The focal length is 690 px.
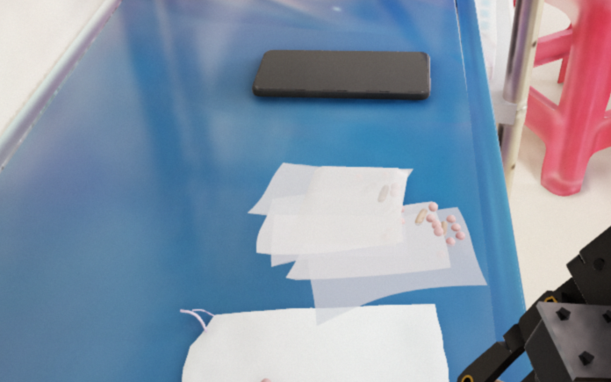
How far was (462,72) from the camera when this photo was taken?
1.996ft

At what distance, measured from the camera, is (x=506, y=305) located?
405 mm

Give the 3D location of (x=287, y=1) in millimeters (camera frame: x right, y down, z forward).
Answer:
(-19, -205, 741)

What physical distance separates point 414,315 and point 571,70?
1.187 m

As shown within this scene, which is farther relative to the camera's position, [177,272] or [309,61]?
[309,61]

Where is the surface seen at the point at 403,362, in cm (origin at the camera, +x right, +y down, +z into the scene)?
(5.4, 9.4, 37.6)

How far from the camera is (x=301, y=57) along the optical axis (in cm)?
62.9

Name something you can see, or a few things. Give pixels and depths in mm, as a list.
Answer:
- translucent bag (374, 210): 438 mm
- black phone (275, 82): 598 mm

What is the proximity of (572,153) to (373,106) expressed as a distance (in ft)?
3.485

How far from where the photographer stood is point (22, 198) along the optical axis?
50.8 cm

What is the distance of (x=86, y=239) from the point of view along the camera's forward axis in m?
0.470

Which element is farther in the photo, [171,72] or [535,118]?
[535,118]

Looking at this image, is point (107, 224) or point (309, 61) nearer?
point (107, 224)

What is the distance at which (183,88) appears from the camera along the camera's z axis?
61.5 cm

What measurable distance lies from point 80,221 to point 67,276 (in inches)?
2.06

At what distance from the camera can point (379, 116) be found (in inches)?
22.17

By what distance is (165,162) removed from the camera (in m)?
0.532

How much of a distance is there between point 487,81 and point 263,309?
0.308 metres
